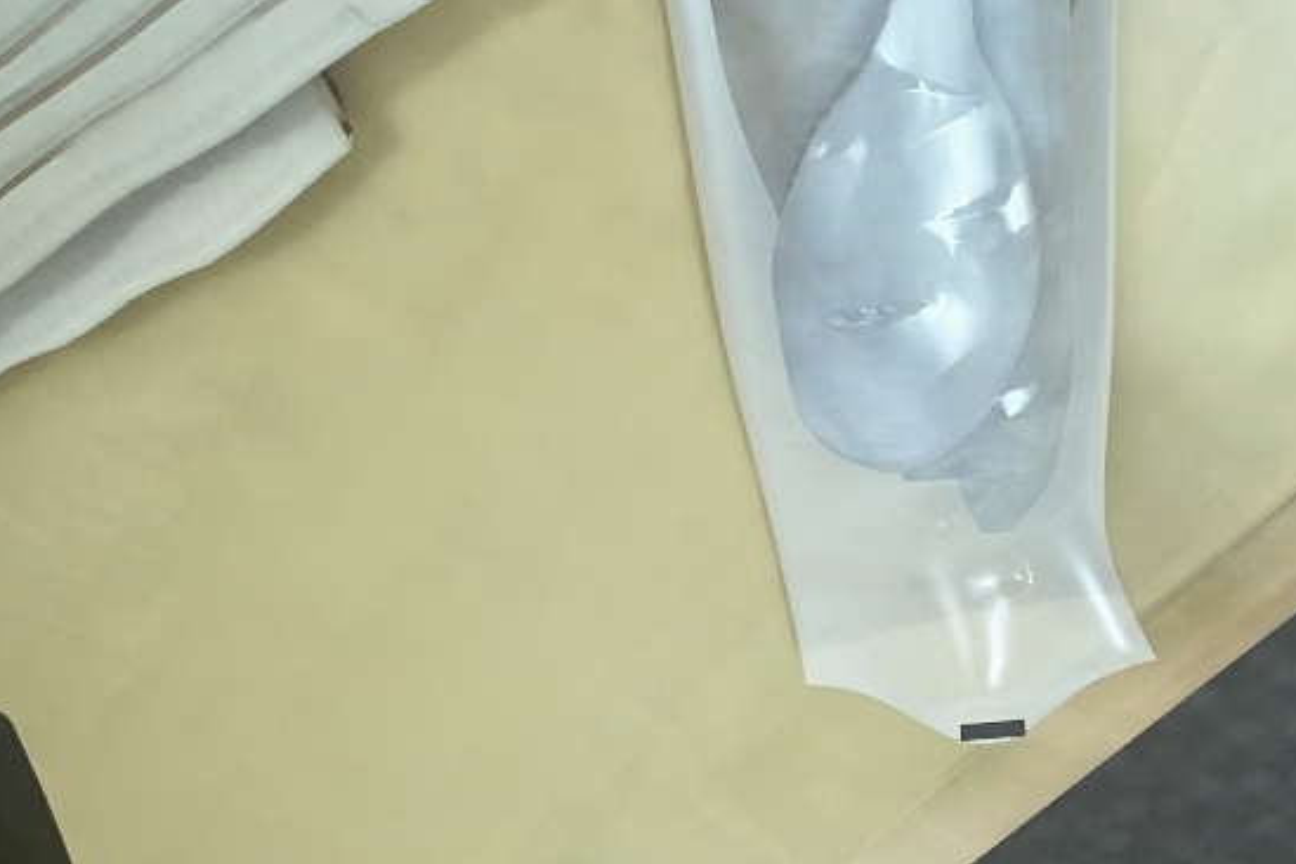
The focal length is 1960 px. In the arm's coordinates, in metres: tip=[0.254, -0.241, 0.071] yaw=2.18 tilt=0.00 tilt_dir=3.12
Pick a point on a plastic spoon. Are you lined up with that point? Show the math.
Plastic spoon: pixel (924, 560)
Going straight down, the gripper lands at: (746, 25)
Error right in the picture: about 0.021 m
Error up in the picture: about -0.076 m
Picture right, in the arm's axes = (cos(yaw), sin(yaw)) = (cos(2.18), sin(2.18)) = (-0.572, 0.820)
Picture up, in the arm's axes = (-sin(yaw), cos(yaw)) = (-0.820, -0.572)
Move = error right * picture right + error up * picture up = 0.021 * (-0.572, 0.820) + (-0.076) * (-0.820, -0.572) = (0.050, 0.061) m
Goal = tip + move = (0.254, -0.241) + (0.050, 0.061) = (0.304, -0.180) m
Distance to move = sqrt(0.050^2 + 0.061^2) = 0.079 m
Lined up (within 0.02 m)? 0.079 >= 0.02, so no
